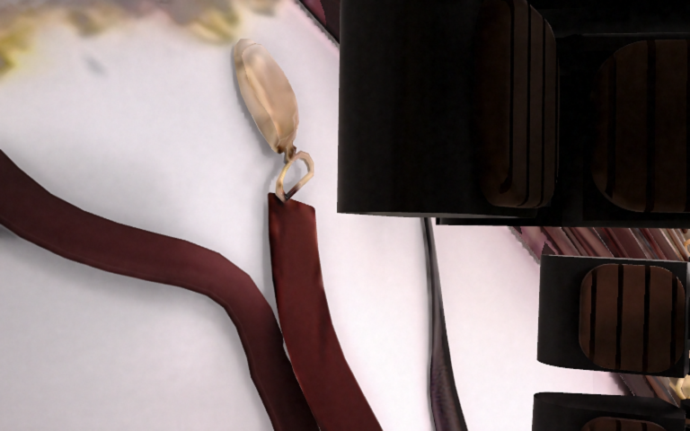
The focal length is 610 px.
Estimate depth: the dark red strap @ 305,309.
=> Around 21.0 cm.
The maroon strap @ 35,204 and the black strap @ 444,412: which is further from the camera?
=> The black strap.
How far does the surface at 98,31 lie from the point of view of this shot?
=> Around 21.3 cm.
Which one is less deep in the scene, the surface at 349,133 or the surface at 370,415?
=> The surface at 349,133.
